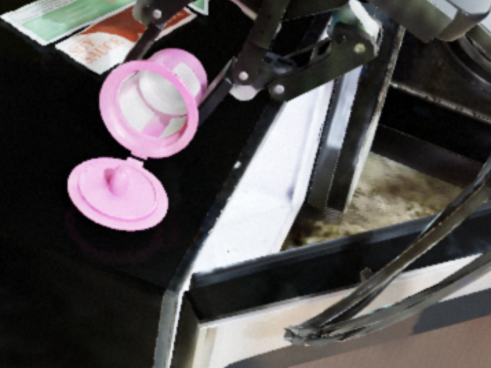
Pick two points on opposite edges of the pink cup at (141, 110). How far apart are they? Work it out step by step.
Actual size ≈ 5.7 cm
Edges: (105, 124), (206, 88)
Size in the image = √((206 − 105)² + (124 − 88)²) = 107 px
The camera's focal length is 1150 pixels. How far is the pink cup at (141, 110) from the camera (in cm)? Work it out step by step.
Distance = focal length × actual size / size in the image = 1150 × 5.7 / 107 = 61.3 cm
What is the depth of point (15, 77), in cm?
64.3
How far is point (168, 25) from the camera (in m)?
0.691
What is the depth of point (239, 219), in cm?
91.1
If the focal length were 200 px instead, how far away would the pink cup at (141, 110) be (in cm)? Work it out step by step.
Distance = focal length × actual size / size in the image = 200 × 5.7 / 107 = 10.7 cm
